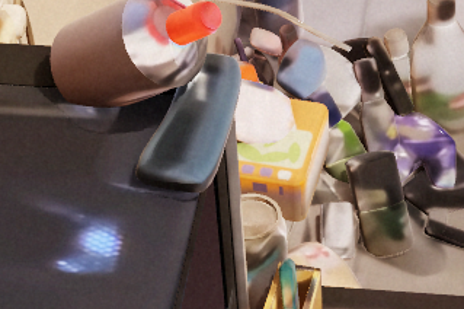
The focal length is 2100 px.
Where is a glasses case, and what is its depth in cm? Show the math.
Location: (189, 162)
Endpoints: (167, 113), (228, 133)
Size in the image = √((228 − 167)² + (133 − 113)²) = 64 px
Physical size ≈ 4.1 cm
Distance = focal length × physical size ÷ size in the image = 2100 × 4.1 ÷ 64 = 134.5 cm
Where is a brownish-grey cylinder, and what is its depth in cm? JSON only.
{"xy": [140, 37], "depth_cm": 126.3}
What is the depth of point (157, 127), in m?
1.30
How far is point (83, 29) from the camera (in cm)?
130.4
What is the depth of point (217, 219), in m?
1.36
